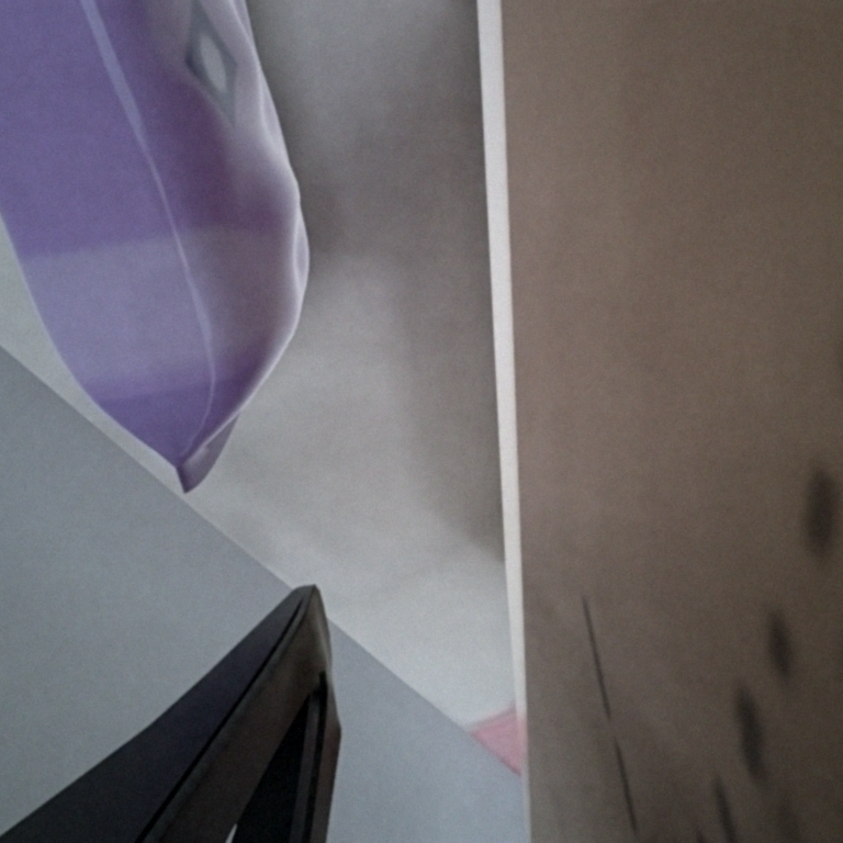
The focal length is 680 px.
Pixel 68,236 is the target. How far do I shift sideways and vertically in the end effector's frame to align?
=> Left 6.3 centimeters, up 4.7 centimeters
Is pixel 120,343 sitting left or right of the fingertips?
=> Left
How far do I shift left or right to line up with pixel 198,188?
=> Left 4.4 centimeters
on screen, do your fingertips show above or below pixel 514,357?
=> Below
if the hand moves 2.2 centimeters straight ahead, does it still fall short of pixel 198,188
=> Yes
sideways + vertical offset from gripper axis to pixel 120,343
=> Left 5.9 centimeters, up 2.9 centimeters
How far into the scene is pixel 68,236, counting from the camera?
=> 10.5 centimeters
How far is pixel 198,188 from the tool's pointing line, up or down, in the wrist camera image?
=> Up 5.3 centimeters
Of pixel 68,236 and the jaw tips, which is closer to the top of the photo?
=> Pixel 68,236
